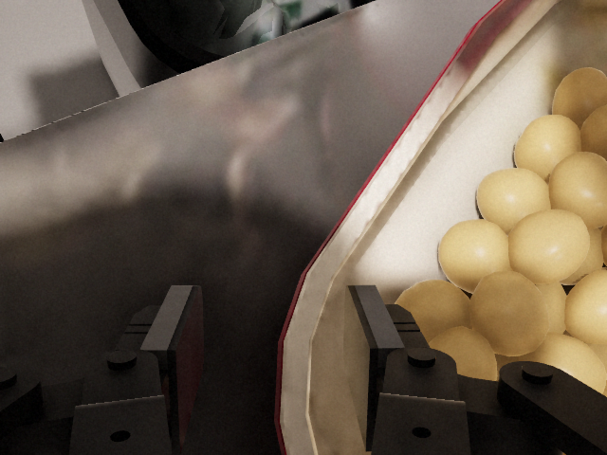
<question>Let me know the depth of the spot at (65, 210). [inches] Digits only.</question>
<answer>7.5</answer>
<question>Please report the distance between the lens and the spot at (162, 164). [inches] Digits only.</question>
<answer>7.9</answer>
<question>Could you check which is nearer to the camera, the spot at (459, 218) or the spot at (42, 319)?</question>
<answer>spot at (42, 319)</answer>
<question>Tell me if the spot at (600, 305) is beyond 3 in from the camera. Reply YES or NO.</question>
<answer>YES</answer>
